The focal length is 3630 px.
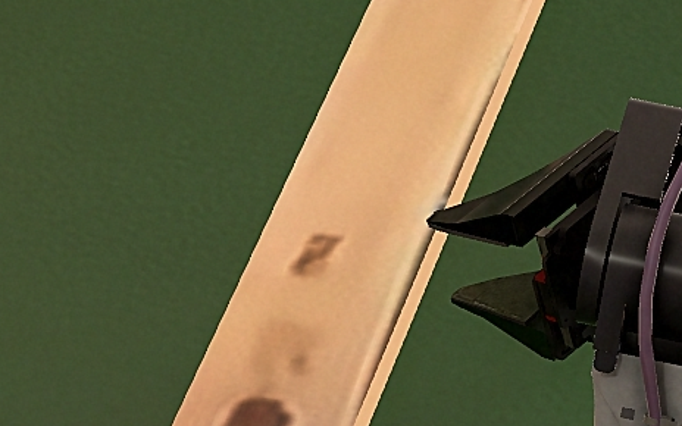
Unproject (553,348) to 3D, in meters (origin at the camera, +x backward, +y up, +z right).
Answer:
(-2.165, -0.081, 0.127)

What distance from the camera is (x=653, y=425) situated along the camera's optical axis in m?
1.77

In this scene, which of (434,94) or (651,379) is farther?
(434,94)

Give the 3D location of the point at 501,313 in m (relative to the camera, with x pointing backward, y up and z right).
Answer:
(-2.185, -0.061, 0.097)

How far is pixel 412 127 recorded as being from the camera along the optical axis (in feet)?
7.62

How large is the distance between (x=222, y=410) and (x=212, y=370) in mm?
36

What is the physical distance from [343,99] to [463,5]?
11.8 cm

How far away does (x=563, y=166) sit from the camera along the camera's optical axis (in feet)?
7.07

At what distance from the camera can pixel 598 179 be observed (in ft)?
7.09

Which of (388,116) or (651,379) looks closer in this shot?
(651,379)

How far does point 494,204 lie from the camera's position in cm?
215.6

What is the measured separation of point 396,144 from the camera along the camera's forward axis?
2312mm

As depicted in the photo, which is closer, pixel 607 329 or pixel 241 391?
pixel 607 329

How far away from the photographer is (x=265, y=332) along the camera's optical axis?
219.5 cm

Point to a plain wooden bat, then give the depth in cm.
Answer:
(363, 237), 225.0 cm

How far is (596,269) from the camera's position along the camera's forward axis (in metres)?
1.76

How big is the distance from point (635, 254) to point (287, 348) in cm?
46.6

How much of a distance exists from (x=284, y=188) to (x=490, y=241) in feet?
0.63
